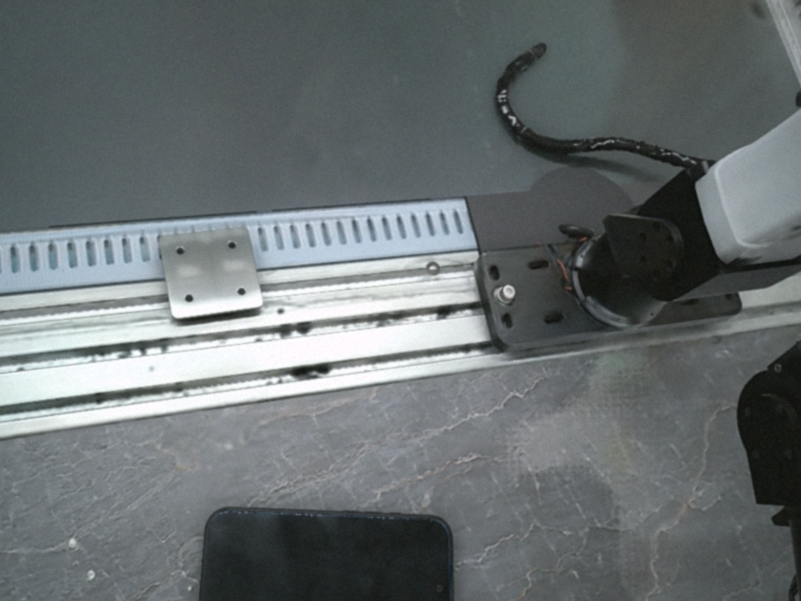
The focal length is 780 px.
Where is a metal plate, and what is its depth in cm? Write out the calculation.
Pixel: (207, 268)
Opposite edges: (164, 278), (255, 265)
Size in pixels = sqrt((255 - 164)^2 + (278 - 265)^2) = 92 px
Real size ≈ 5.8 cm
Depth = focal length * real size / size in pixels = 780 * 5.8 / 92 = 49.2 cm
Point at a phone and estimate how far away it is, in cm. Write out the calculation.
Pixel: (342, 554)
Opposite edges: (205, 573), (450, 576)
Size in pixels = sqrt((450 - 205)^2 + (576 - 573)^2) = 245 px
Real size ≈ 14.6 cm
Depth = focal length * real size / size in pixels = 780 * 14.6 / 245 = 46.5 cm
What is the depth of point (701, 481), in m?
0.56
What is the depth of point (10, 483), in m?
0.45
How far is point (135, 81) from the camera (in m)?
0.54
